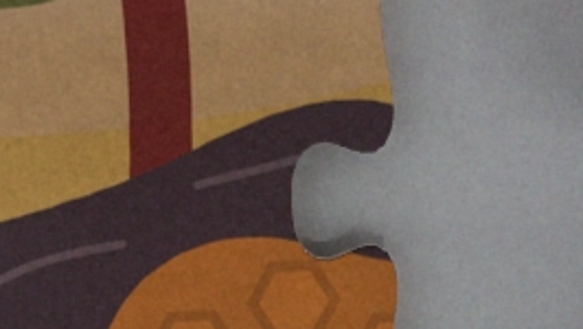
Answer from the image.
**Question:** Depth of point column 538, row 40 from the viewer in mm?
**Answer:** 149

**Question:** Not the pixel distance, the real one: how far is point column 165, row 167 from point column 538, row 40 in mm?
**Answer:** 42

**Question:** I need to know if point column 264, row 279 is closer than 90 millimetres to the camera.
**Answer:** No.

**Question:** Quick one: depth of point column 49, row 137 in mm?
**Answer:** 142

**Question:** How far would I have to move to get from point column 264, row 279 to point column 58, row 314 in a straight line in mm?
**Answer:** 22

**Question:** How far away from the viewer does point column 58, row 314 sit in mm?
**Answer:** 144

**Question:** what is distance of point column 242, row 222 to the camera
(in mm)
**Answer:** 145

